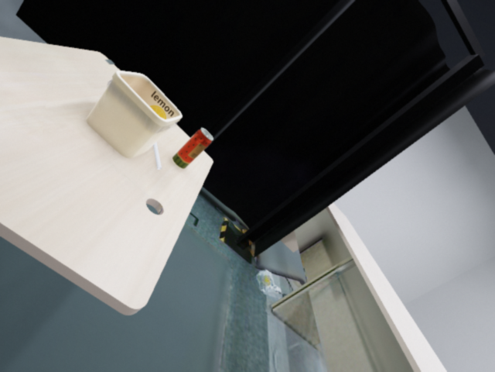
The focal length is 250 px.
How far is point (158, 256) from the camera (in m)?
0.514
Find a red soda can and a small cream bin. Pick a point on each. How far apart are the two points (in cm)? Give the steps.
Red soda can: at (182, 161), depth ≈ 81.1 cm
Small cream bin: at (134, 108), depth ≈ 58.9 cm
Difference in the image plane ≈ 11.7 cm
Depth difference = 81.1 - 58.9 = 22.2 cm
Distance = √(difference in the image plane² + depth difference²) = √(11.7² + 22.2²) = 25.1 cm
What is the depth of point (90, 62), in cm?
84.4
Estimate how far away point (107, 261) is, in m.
0.420
